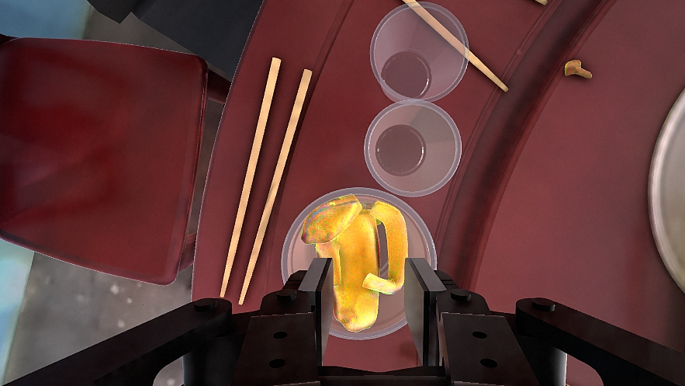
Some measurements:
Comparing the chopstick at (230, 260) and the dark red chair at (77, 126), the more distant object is the dark red chair.
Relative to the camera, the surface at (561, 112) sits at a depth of 11.8 inches.
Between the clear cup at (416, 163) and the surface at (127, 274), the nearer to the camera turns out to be the clear cup at (416, 163).
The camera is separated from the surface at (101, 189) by 28.0 inches.
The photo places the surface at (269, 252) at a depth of 14.2 inches.
